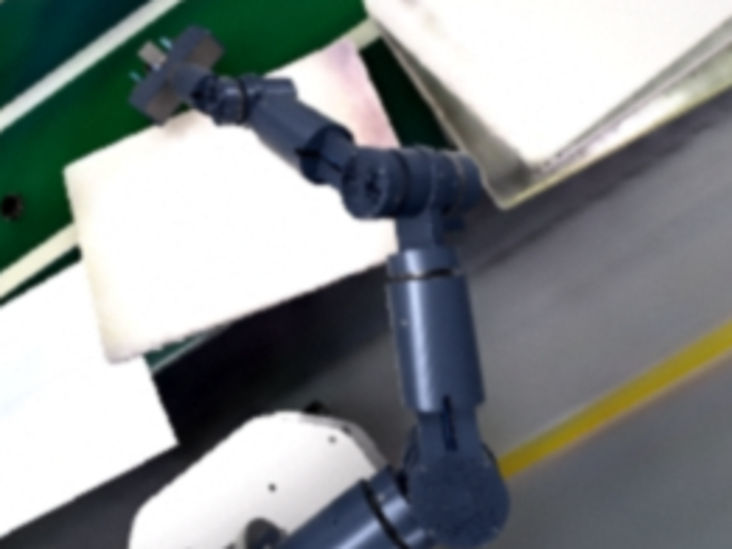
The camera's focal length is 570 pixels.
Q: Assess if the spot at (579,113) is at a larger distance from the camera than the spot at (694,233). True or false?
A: false
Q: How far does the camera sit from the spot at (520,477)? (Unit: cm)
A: 139 cm
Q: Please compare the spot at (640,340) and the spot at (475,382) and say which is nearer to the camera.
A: the spot at (475,382)
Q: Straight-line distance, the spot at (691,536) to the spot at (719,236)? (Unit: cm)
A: 63 cm
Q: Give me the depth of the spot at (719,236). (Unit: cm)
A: 142 cm
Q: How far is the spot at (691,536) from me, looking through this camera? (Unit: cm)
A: 134 cm
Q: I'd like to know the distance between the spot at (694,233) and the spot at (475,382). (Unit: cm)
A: 107 cm
